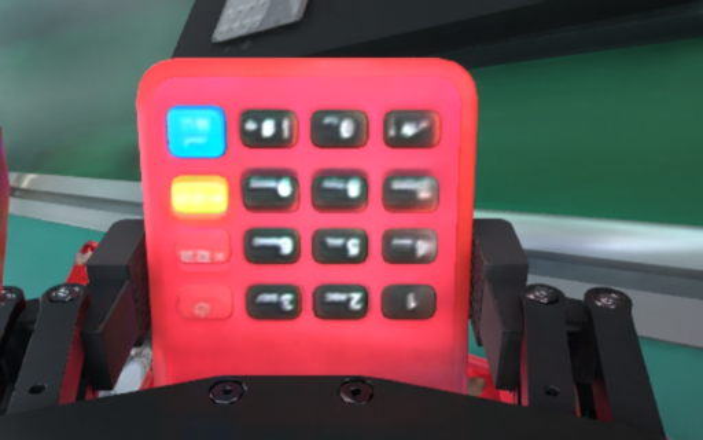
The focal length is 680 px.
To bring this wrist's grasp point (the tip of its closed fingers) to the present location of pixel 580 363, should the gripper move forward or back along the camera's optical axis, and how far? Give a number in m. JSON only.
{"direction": "back", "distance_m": 0.024}

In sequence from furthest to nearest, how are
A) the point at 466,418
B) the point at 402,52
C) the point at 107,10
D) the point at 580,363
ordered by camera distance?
the point at 107,10 > the point at 402,52 > the point at 580,363 > the point at 466,418

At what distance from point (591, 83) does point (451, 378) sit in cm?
19.6

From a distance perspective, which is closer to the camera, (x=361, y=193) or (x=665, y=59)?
(x=361, y=193)

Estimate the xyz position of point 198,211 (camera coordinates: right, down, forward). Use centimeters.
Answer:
(-2.8, -0.2, 12.5)

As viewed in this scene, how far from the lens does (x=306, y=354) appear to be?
13.1 centimetres

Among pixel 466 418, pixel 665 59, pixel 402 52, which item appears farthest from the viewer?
pixel 402 52

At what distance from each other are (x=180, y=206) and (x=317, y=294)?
30mm

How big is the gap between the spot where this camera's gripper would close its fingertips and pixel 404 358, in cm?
2.5

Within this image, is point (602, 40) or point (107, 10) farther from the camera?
point (107, 10)

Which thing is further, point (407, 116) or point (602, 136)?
point (602, 136)

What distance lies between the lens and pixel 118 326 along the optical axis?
0.114m

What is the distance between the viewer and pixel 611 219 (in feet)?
0.798

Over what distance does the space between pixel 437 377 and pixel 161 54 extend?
0.501 m

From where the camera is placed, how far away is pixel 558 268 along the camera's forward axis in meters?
0.259

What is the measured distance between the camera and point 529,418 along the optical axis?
79mm

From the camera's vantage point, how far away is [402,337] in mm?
131

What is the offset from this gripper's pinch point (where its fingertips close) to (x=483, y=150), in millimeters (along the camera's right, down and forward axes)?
(68, -41, 172)

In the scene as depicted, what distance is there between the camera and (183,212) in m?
0.125

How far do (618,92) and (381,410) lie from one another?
0.234m

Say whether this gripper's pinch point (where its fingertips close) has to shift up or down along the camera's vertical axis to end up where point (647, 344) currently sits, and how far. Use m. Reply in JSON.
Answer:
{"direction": "down", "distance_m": 0.031}

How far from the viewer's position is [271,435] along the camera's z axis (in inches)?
3.04

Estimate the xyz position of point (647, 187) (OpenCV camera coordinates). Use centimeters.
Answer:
(11.0, -1.2, 25.1)

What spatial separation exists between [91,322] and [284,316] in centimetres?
3.6

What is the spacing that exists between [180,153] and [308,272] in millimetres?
32

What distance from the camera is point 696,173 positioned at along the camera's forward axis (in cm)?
24.1

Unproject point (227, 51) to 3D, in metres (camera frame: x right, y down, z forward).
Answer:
(-0.078, -0.106, 0.425)
